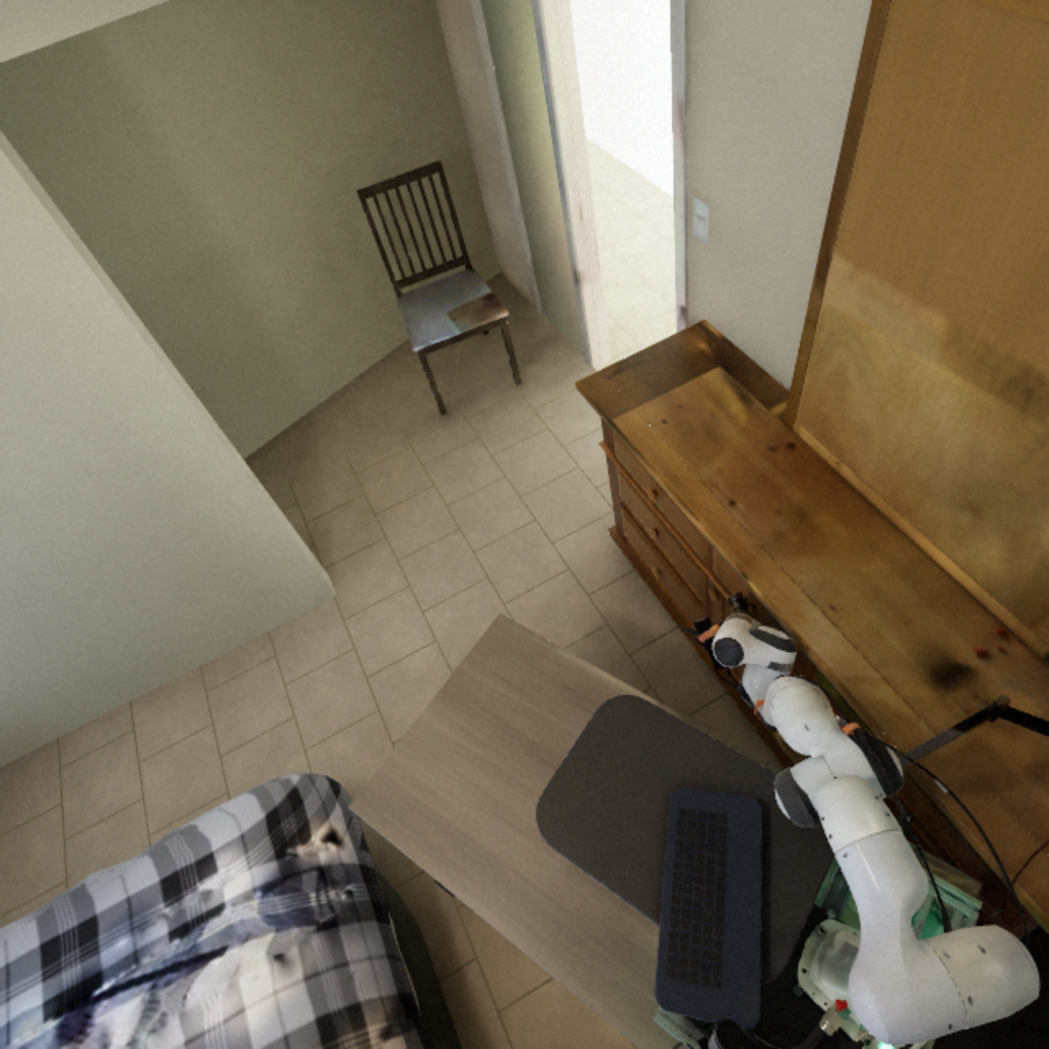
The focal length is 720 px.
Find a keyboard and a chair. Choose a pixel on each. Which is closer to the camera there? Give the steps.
Keyboard: at (710, 943), depth ≈ 123.5 cm
Chair: at (479, 320), depth ≈ 324.8 cm
Comparison: 123.5 < 324.8
Answer: keyboard
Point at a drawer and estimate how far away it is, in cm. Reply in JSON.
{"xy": [636, 507], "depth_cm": 244.9}
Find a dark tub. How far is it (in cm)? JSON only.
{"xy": [640, 741], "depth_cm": 149.1}
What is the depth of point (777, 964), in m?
1.221
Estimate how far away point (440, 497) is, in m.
3.245
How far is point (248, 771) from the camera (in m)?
2.617
